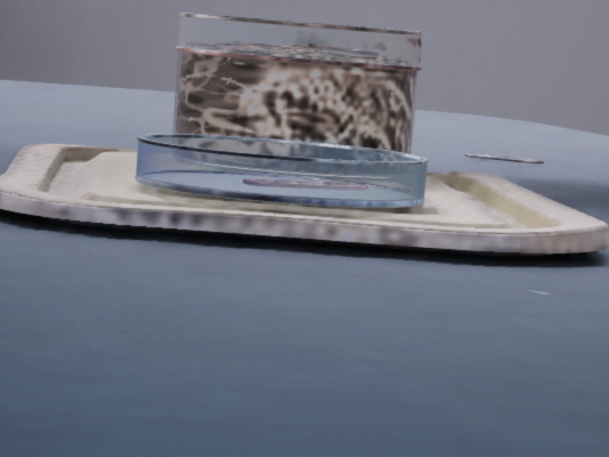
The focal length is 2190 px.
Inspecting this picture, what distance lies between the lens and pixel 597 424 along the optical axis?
248mm

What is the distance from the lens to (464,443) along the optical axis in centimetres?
23.0

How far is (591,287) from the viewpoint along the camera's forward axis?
0.387 metres

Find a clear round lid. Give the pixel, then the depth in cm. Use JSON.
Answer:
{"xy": [353, 184], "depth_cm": 42.9}

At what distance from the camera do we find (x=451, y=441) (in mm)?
231

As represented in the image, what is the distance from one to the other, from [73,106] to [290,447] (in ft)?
2.268

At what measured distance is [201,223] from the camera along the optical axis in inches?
15.98

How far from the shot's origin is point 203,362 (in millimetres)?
269

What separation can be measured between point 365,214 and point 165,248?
0.055 m

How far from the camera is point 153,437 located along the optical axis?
22.0cm

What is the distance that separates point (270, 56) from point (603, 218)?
3.79 inches

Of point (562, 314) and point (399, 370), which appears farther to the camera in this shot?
point (562, 314)

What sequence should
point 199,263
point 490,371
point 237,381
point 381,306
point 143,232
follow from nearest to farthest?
1. point 237,381
2. point 490,371
3. point 381,306
4. point 199,263
5. point 143,232

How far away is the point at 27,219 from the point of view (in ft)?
1.398

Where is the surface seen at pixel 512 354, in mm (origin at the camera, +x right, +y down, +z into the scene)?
(28, 17, 297)

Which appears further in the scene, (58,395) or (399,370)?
(399,370)

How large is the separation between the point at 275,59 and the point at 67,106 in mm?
401

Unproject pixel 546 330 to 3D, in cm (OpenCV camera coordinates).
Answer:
(3.6, 1.5, 32.4)
